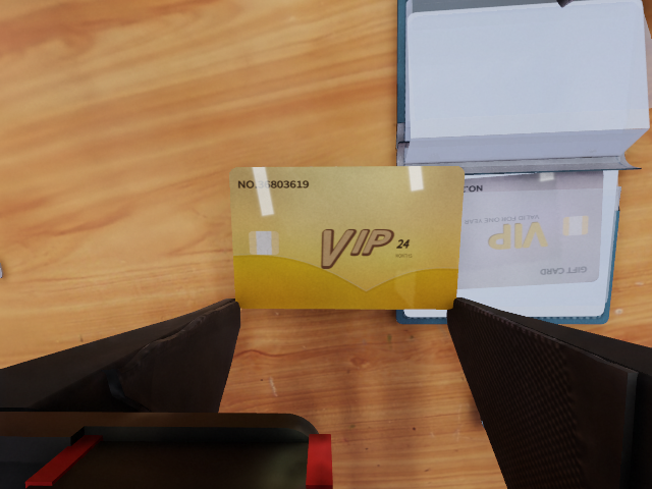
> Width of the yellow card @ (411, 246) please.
Around 5.4 cm across.
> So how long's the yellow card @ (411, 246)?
I'd guess 8.5 cm.
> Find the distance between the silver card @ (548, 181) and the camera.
The depth is 13.7 cm.
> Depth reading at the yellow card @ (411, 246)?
That's 11.0 cm.
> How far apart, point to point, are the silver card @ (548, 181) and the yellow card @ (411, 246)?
Best guess: 8.3 cm.
